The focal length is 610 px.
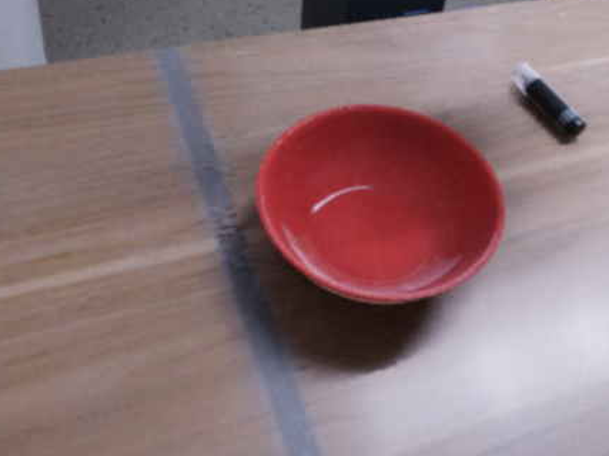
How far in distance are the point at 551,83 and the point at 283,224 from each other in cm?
31.2

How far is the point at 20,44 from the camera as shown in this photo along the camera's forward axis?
1387 millimetres

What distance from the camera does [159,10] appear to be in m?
1.98

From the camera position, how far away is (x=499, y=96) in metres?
0.53

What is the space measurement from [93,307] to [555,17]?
0.53 meters

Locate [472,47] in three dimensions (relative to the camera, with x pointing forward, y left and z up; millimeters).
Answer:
(570, -167, 178)

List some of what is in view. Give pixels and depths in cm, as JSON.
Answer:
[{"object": "red dish", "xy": [370, 218], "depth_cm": 43.7}]

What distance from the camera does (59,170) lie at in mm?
461

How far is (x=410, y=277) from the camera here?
0.41 metres

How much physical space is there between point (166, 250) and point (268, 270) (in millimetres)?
71

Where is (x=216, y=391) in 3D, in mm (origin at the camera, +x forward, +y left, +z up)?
(367, 49, -94)

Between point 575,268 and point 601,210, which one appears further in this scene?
point 601,210

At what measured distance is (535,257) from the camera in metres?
0.43

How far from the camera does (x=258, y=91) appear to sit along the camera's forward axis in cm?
51.9

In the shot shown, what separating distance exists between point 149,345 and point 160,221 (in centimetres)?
9.3

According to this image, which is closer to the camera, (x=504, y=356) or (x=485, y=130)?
(x=504, y=356)

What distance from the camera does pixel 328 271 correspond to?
1.331 feet
